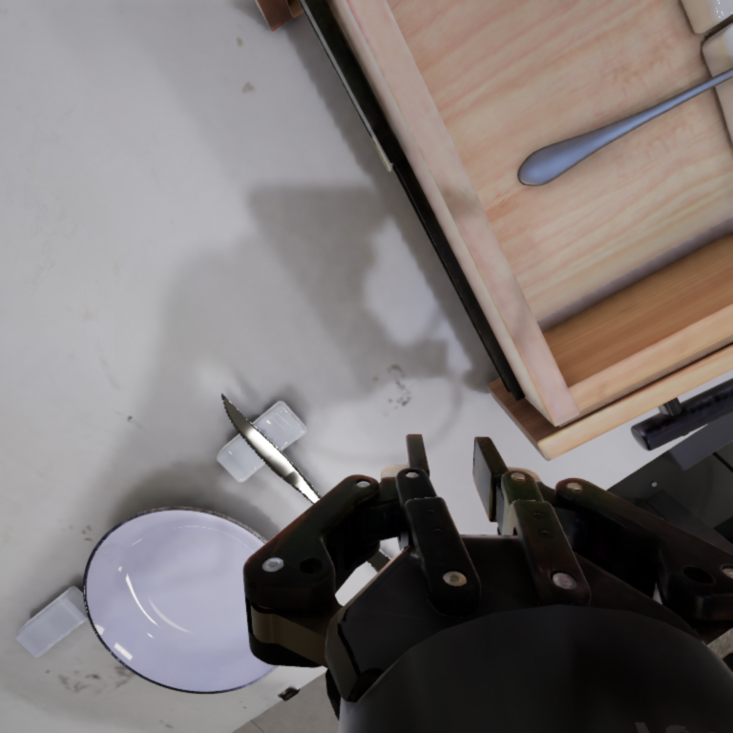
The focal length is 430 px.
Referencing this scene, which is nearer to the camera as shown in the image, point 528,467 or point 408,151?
point 408,151

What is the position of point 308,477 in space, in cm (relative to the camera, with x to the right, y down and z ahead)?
(-4.9, 9.4, 36.5)

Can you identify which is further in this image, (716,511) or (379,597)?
(716,511)

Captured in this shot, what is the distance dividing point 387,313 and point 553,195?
136 mm

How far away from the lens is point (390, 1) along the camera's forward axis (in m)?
0.253

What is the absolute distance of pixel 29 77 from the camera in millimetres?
300

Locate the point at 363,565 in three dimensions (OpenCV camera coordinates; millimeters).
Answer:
(-3, 177, 384)

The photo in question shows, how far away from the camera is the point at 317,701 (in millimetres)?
1117

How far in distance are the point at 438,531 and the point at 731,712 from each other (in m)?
0.069

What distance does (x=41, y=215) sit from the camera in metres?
0.322

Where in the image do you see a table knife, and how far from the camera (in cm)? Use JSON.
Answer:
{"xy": [303, 488], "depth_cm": 35.1}

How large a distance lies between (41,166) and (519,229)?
344mm

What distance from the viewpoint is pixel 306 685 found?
110.5 centimetres

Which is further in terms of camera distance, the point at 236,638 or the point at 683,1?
the point at 236,638

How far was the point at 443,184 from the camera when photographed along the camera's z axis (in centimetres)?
19.9

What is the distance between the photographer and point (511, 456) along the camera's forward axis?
35.5 centimetres

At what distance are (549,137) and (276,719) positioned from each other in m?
1.422

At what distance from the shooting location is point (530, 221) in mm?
286
